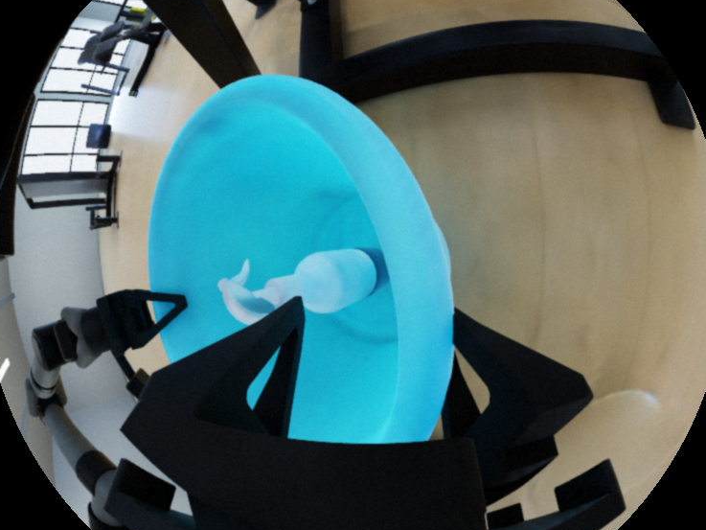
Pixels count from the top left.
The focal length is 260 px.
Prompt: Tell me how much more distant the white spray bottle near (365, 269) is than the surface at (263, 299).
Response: 100 mm.

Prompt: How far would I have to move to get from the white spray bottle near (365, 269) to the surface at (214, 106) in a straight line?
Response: 229 mm.

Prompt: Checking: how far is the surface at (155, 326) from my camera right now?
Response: 225 mm.

